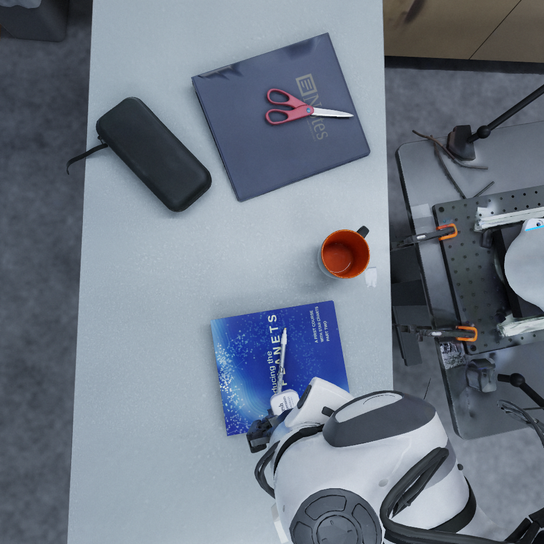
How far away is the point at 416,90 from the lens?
64.15 inches

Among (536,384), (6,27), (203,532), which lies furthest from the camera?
(6,27)

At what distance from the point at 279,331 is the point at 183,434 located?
0.265 m

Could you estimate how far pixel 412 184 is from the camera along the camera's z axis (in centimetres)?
78.5

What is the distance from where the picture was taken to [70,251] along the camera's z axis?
4.872 feet

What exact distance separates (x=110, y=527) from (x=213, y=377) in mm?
321

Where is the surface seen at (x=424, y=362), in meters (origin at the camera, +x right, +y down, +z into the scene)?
(0.603, 0.358, 1.522)

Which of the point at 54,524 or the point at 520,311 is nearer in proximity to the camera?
the point at 520,311

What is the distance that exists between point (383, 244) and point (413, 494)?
543 millimetres

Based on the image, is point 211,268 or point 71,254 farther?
point 71,254

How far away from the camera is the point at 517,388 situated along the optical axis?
0.760m

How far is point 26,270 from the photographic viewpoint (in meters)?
1.469

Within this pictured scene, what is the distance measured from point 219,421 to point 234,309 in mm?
212

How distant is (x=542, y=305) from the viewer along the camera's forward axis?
27.80 inches

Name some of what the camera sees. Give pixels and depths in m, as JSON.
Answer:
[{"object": "red handled scissors", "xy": [301, 112], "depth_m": 0.766}, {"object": "dry erase marker", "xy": [283, 354], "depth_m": 0.704}, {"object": "dark blue binder", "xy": [312, 62], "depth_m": 0.775}, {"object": "black mug", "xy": [343, 250], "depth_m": 0.764}, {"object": "black hard case", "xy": [135, 121], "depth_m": 0.717}]

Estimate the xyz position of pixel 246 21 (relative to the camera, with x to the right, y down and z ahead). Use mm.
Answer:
(-53, -526, 809)

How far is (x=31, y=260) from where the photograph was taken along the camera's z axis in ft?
4.834

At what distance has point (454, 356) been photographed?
0.758m
